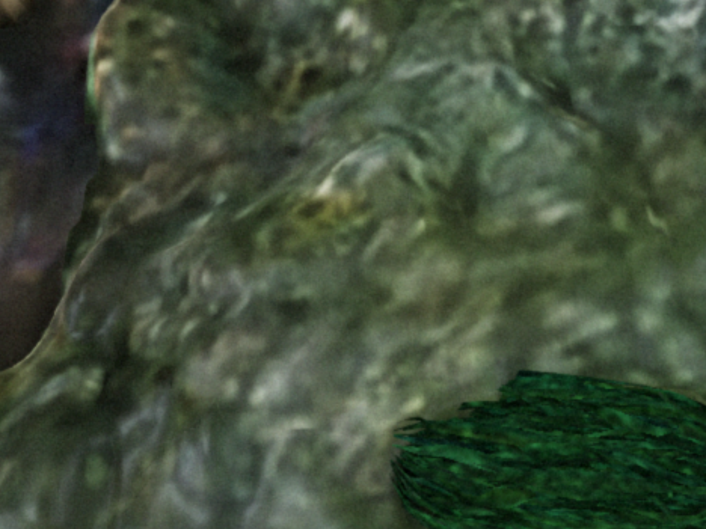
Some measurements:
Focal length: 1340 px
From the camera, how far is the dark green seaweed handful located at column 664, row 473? 39.9 centimeters
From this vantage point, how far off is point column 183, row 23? 50.8 centimeters
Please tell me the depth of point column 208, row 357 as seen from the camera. 40.8 centimeters
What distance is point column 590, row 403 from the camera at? 41.0 centimeters
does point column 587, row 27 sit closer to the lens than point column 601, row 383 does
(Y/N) N
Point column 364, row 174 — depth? 44.1 centimeters
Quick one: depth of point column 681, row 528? 39.2 centimeters
